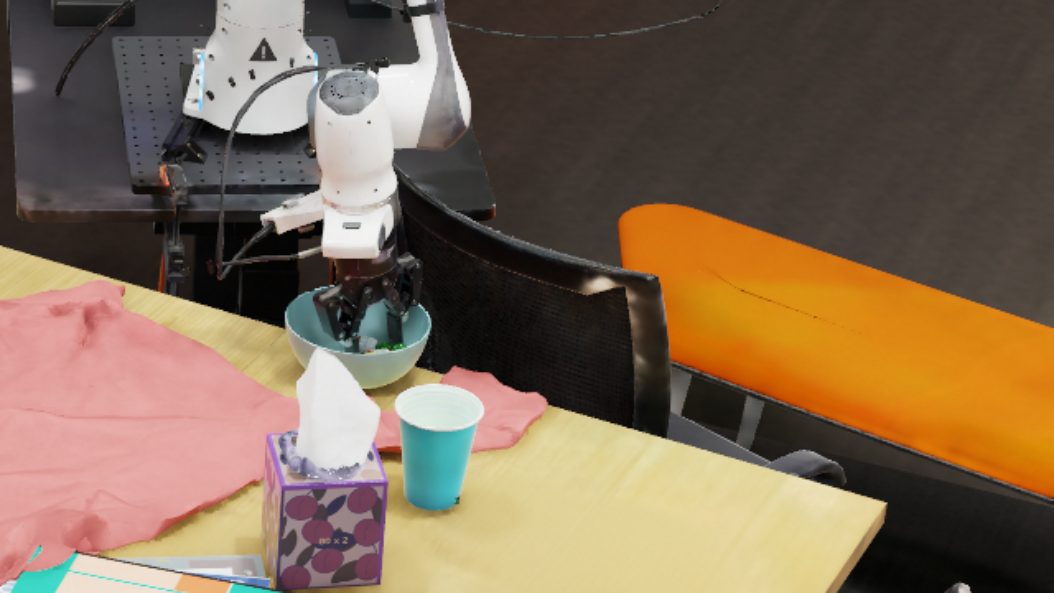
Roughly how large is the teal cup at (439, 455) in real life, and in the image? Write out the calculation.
Real size ≈ 13.8 cm
Edges: (439, 384), (439, 510)
Size in pixels = 510 − 384 = 126 px
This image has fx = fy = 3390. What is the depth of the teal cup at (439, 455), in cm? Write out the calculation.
Distance from the camera = focal length × real size ÷ size in pixels = 3390 × 13.8 ÷ 126 = 371.3 cm
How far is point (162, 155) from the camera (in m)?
4.28
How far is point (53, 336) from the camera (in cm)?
393.6
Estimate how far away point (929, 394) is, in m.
4.80
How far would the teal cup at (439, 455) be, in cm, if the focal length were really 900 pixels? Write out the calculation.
Distance from the camera = focal length × real size ÷ size in pixels = 900 × 13.8 ÷ 126 = 98.6 cm
